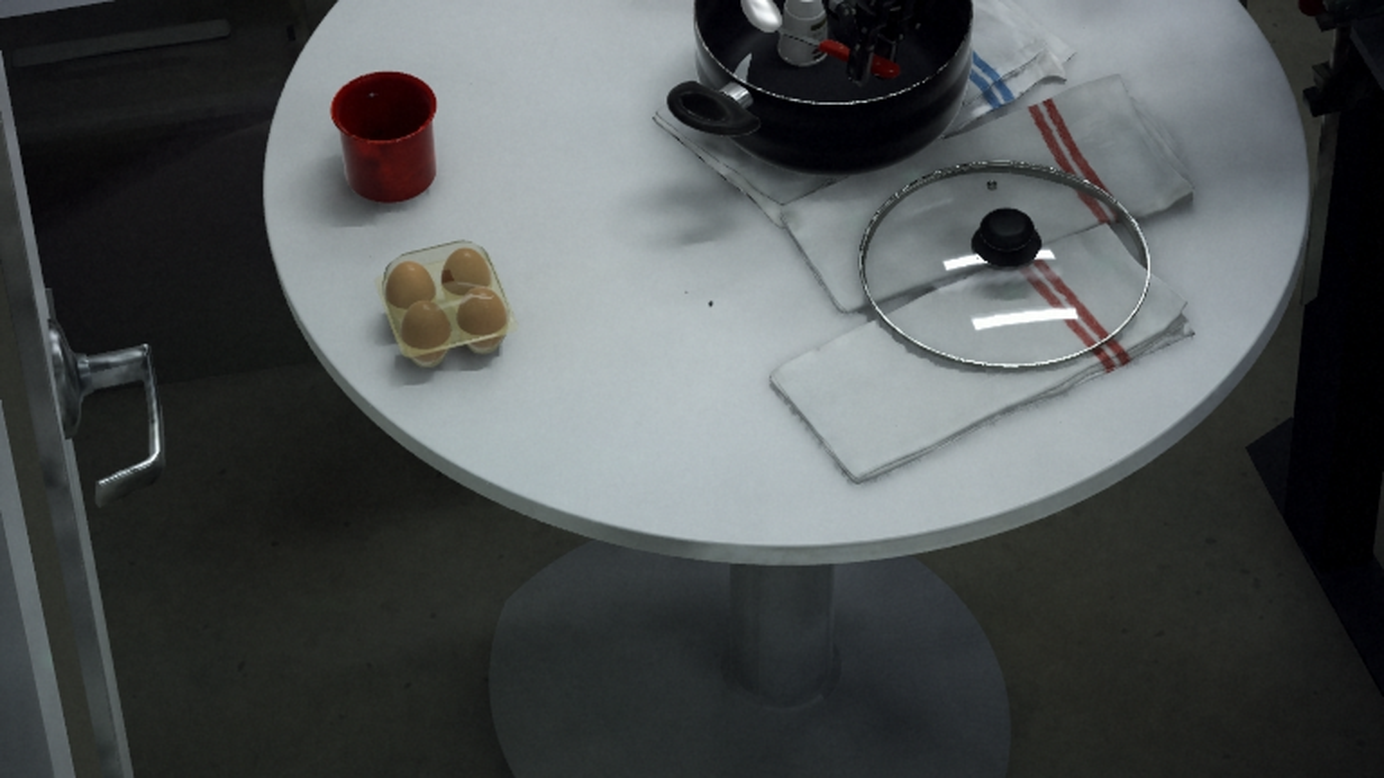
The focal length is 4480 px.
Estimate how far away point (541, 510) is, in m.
3.621
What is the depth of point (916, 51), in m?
3.966
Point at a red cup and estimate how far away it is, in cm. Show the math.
Position in the image: (390, 162)
Opposite edges: (382, 72), (382, 203)
Size in pixels = 203 - 72 = 131 px
Real size ≈ 11.3 cm
Distance = focal length × real size / size in pixels = 4480 × 11.3 / 131 = 386.4 cm
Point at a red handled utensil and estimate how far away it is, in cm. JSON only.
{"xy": [768, 9], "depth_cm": 390.3}
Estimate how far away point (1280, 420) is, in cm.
460.5
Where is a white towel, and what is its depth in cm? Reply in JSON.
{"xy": [916, 411], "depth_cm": 366.5}
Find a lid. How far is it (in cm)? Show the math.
Position in the image: (948, 285)
Opposite edges: (860, 264), (1151, 264)
Size in pixels = 1151 - 860 = 291 px
Real size ≈ 24.5 cm
Distance = focal length × real size / size in pixels = 4480 × 24.5 / 291 = 377.2 cm
